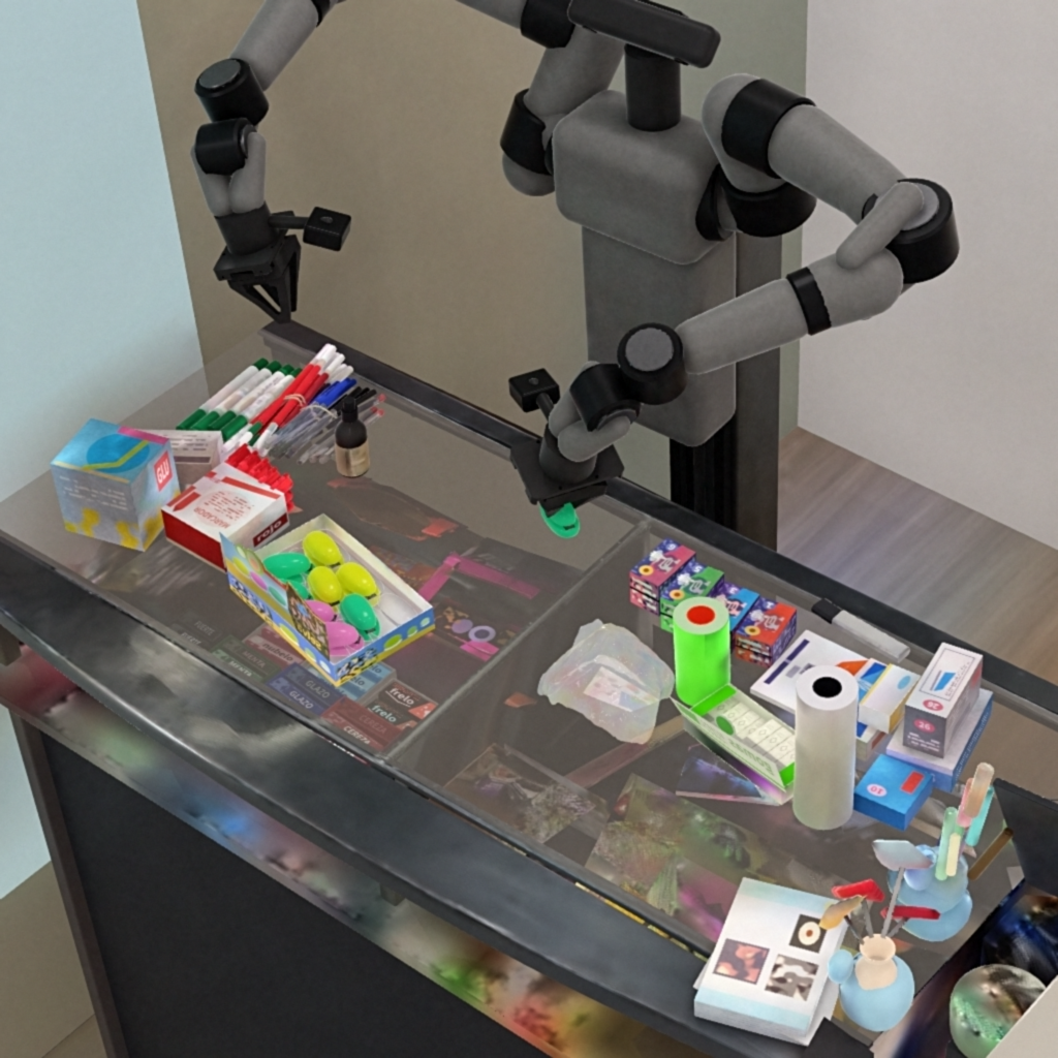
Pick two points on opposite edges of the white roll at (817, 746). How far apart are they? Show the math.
Physical size ≈ 5.5 cm
Endpoints: (794, 746), (855, 748)
Apparent size = √((855 − 794)² + (748 − 746)²) = 61 px
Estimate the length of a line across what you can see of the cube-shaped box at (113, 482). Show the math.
Physical size ≈ 12.6 cm
Endpoints: (98, 539), (129, 427)
Apparent size = √((129 − 98)² + (539 − 427)²) = 116 px
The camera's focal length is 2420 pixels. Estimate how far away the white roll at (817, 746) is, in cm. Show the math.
Distance from the camera = focal length × physical size / apparent size = 2420 × 5.5 / 61 = 218.2 cm
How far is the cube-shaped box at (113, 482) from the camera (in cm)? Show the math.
Distance from the camera = focal length × physical size / apparent size = 2420 × 12.6 / 116 = 262.9 cm
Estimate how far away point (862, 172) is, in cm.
237.2
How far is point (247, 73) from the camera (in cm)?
252.6
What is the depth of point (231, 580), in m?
2.538
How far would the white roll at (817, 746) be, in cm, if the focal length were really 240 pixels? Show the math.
Distance from the camera = focal length × physical size / apparent size = 240 × 5.5 / 61 = 21.6 cm
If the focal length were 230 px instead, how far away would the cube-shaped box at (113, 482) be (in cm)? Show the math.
Distance from the camera = focal length × physical size / apparent size = 230 × 12.6 / 116 = 25.0 cm
